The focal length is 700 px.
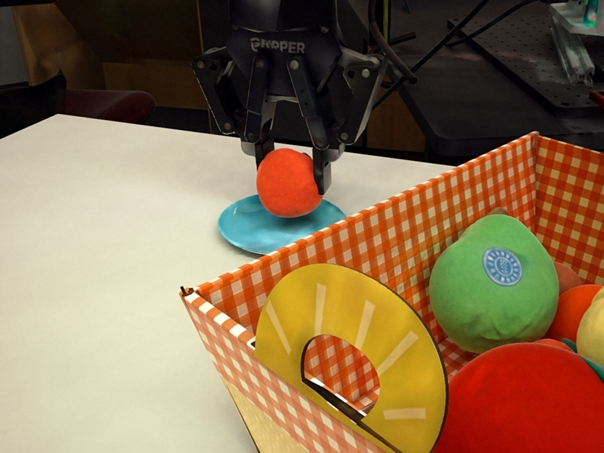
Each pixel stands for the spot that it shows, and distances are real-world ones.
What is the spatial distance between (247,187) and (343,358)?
29.6cm

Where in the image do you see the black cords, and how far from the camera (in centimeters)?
(370, 11), 94.7 centimeters

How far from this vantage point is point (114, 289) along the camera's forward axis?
18.57 inches

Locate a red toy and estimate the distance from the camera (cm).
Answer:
(283,172), 49.9 cm

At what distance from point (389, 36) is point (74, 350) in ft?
2.55

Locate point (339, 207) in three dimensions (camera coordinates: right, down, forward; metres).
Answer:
(0.031, -0.015, 0.572)

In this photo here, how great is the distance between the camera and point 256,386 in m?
0.27

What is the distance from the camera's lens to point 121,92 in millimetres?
2002

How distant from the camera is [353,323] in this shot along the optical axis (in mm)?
223

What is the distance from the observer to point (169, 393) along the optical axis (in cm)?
37.7

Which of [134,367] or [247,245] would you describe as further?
[247,245]

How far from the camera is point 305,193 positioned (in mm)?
503

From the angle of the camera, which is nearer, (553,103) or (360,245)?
(360,245)

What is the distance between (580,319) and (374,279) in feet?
0.56

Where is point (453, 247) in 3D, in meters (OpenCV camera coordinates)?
(0.074, 0.011, 0.341)

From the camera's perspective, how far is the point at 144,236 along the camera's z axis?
53.9 centimetres

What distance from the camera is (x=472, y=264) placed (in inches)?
13.09

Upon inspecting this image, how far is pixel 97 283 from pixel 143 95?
155.7 centimetres

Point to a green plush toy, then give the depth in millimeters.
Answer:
(501,281), 331 millimeters
